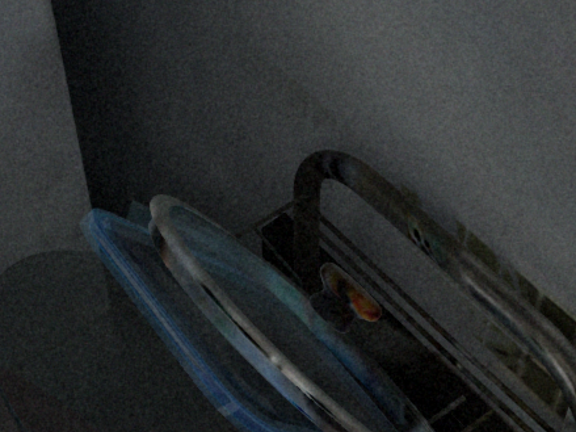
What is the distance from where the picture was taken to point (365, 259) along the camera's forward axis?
691 millimetres

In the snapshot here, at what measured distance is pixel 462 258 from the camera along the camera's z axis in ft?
2.044

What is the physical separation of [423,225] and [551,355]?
9.4 centimetres

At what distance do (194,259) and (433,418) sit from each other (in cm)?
20.9

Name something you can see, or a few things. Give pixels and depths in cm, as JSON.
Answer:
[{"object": "metal dish rack", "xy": [407, 212], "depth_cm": 64.4}, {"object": "glass pan lid", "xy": [329, 391], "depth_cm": 51.5}]

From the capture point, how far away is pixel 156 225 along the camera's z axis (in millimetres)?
550

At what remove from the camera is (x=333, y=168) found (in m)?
0.675

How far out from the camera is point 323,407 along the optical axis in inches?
19.73

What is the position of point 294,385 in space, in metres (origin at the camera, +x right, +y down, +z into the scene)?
(0.003, 0.069, 0.506)

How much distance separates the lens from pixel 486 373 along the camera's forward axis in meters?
0.642

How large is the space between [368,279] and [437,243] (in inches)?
3.13

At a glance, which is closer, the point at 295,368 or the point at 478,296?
the point at 295,368

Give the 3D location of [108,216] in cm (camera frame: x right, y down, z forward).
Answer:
(-8.2, 0.0, 56.1)

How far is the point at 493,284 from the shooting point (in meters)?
0.612

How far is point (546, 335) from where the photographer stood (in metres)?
0.593

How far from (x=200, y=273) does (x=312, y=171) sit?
0.190m
